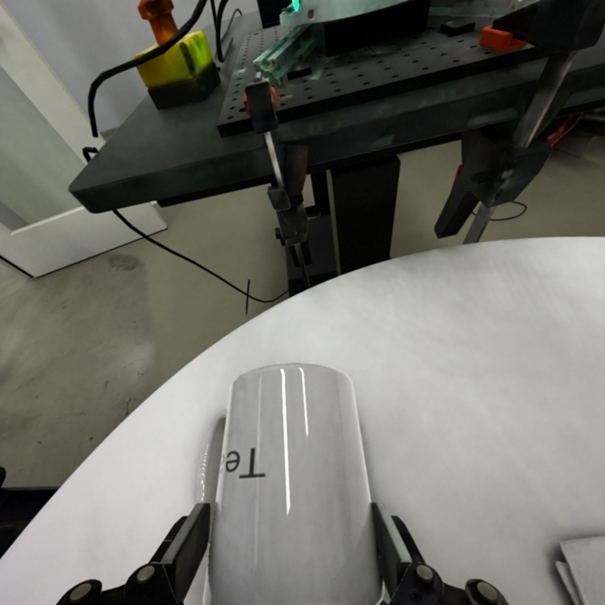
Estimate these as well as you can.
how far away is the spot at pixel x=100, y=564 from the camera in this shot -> roughly 16.9 centimeters
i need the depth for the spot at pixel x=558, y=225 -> roughly 118.6 centimeters
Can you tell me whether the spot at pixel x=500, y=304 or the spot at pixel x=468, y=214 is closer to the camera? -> the spot at pixel x=500, y=304
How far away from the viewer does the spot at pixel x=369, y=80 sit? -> roughly 22.8 centimeters
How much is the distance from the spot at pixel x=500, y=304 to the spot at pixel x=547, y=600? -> roughly 18.5 centimeters
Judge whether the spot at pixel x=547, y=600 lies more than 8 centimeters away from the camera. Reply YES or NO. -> YES
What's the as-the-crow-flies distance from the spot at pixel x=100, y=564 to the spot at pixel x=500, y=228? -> roughly 162.8 centimeters
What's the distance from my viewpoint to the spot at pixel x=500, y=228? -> roughly 123.9 centimeters
